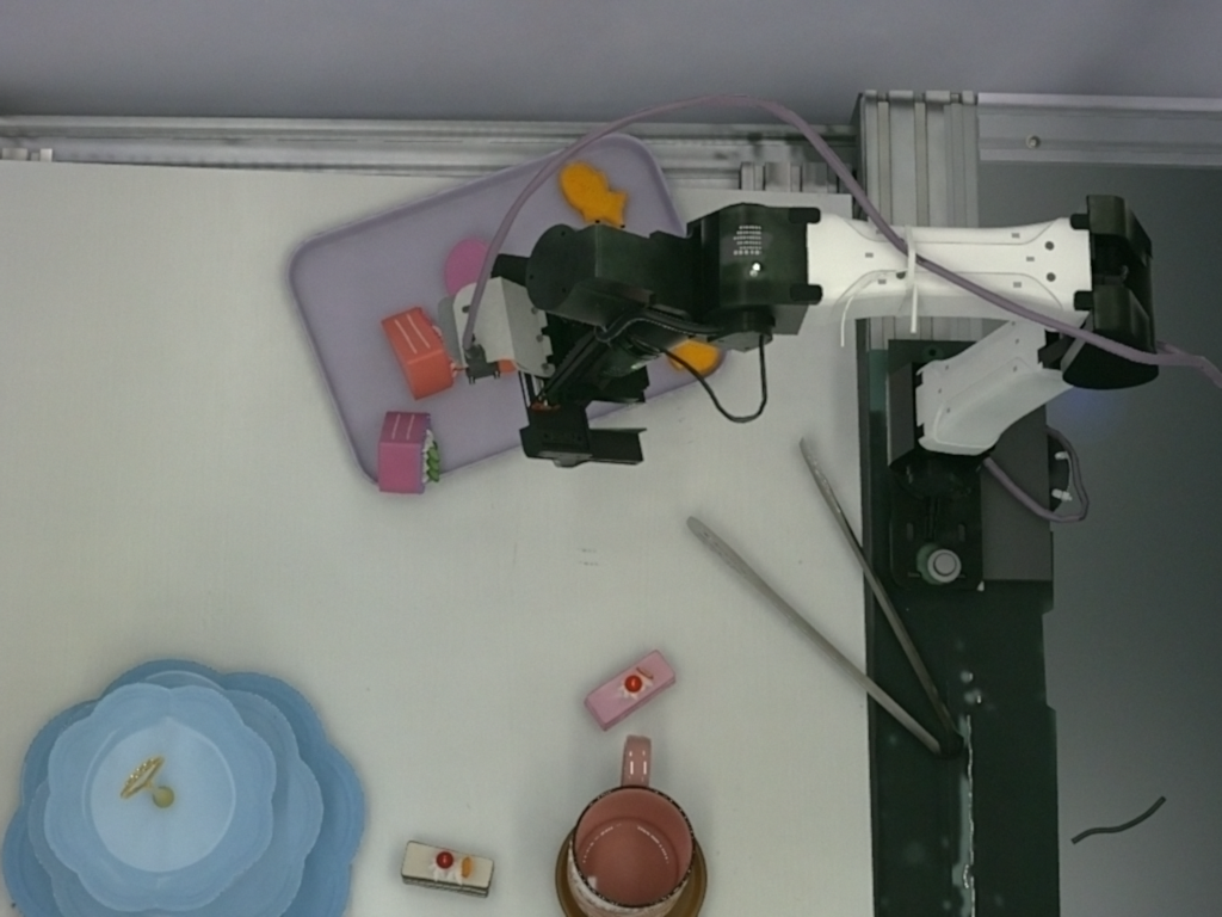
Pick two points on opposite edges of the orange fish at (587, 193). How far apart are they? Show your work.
Real size ≈ 5.2 cm
Edge pixels: (560, 188), (625, 200)
Size in pixels = sqrt((625 - 560)^2 + (200 - 188)^2) = 66 px
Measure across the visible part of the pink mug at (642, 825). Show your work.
Real size ≈ 8.3 cm
Edge pixels: (575, 825), (691, 825)
Size in pixels = 691 - 575 = 116 px
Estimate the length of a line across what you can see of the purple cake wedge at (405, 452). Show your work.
Real size ≈ 4.5 cm
Edge pixels: (378, 452), (436, 452)
Size in pixels = 436 - 378 = 58 px
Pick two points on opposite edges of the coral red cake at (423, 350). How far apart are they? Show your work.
Real size ≈ 7.3 cm
Edge pixels: (406, 310), (442, 391)
Size in pixels = sqrt((442 - 406)^2 + (391 - 310)^2) = 89 px
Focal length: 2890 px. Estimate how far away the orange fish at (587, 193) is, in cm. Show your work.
Distance = focal length * real size / size in pixels = 2890 * 5.2 / 66 = 227.7 cm
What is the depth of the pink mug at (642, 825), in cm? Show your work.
Distance = focal length * real size / size in pixels = 2890 * 8.3 / 116 = 206.8 cm
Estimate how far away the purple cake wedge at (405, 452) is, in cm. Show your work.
Distance = focal length * real size / size in pixels = 2890 * 4.5 / 58 = 224.2 cm
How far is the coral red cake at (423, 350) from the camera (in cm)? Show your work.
Distance = focal length * real size / size in pixels = 2890 * 7.3 / 89 = 237.0 cm
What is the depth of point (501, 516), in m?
2.232
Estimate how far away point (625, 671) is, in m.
2.167
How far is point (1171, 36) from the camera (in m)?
2.259
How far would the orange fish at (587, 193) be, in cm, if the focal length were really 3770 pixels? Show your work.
Distance = focal length * real size / size in pixels = 3770 * 5.2 / 66 = 297.0 cm
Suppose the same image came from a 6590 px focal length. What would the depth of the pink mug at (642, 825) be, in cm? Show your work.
Distance = focal length * real size / size in pixels = 6590 * 8.3 / 116 = 471.5 cm
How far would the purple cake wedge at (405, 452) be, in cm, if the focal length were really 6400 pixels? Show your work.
Distance = focal length * real size / size in pixels = 6400 * 4.5 / 58 = 496.6 cm
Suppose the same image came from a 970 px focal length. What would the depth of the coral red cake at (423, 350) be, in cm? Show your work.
Distance = focal length * real size / size in pixels = 970 * 7.3 / 89 = 79.6 cm
